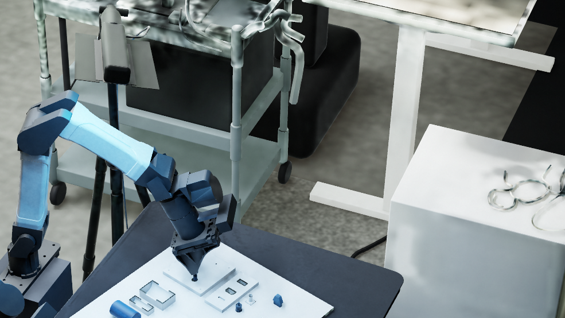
the large blue cylinder at column 117, row 310 depth estimate ... 289 cm
the light stand at column 109, row 61 depth estimate ... 242 cm
the surface at column 424, row 195 depth estimate ... 355 cm
the surface at column 529, row 271 depth estimate ... 350 cm
the surface at column 77, row 157 depth estimate ... 435 cm
the surface at column 492, row 234 depth estimate ... 348 cm
